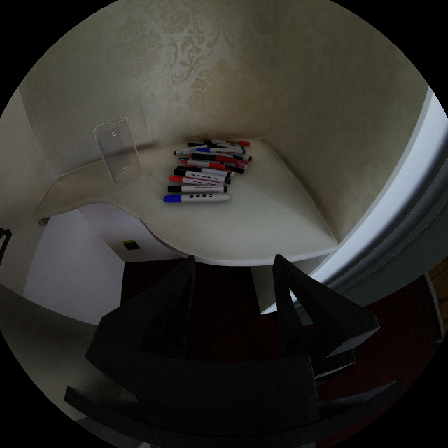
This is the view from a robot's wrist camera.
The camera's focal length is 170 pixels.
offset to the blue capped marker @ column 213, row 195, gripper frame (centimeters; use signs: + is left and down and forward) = (3.6, 5.3, 25.1)
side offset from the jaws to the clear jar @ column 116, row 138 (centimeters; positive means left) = 26.8
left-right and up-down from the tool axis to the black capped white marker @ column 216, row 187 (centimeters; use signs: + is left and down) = (3.0, 4.5)
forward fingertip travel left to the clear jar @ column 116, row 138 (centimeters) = 28.3
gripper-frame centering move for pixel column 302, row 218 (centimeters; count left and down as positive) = (-15.8, 8.6)
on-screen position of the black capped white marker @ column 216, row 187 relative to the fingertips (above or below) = above
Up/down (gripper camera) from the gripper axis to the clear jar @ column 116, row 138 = up
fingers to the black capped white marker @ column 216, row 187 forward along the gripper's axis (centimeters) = 27.8
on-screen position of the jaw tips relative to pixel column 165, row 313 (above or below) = above
